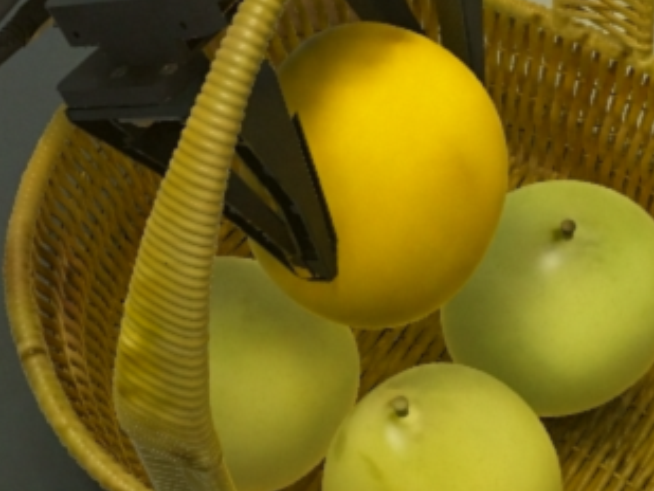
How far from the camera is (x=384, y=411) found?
63.3 cm

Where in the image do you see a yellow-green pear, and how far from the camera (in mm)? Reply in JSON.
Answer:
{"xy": [466, 443], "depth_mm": 631}

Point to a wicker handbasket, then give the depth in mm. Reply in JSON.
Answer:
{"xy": [153, 373], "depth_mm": 511}

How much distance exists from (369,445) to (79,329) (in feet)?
0.399

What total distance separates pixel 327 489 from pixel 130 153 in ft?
0.413

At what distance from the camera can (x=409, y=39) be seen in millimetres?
609

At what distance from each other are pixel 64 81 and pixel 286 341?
4.55 inches

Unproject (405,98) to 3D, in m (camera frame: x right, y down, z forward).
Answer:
(0.022, -0.041, 0.596)

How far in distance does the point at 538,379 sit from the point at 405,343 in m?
0.079

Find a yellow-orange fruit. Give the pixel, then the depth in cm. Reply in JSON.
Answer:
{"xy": [409, 197], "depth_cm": 59.3}

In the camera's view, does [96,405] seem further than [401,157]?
Yes

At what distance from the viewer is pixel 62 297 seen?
27.57 inches

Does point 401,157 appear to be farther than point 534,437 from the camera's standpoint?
No

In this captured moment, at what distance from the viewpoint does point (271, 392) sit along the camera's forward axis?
65.0 centimetres

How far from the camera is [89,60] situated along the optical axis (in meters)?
0.593

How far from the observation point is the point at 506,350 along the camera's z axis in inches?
26.18

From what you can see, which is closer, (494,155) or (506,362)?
(494,155)

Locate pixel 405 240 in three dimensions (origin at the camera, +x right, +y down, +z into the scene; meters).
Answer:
(0.022, -0.001, 0.596)

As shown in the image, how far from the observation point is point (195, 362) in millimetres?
504

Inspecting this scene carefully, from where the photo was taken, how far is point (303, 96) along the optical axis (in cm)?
60.7
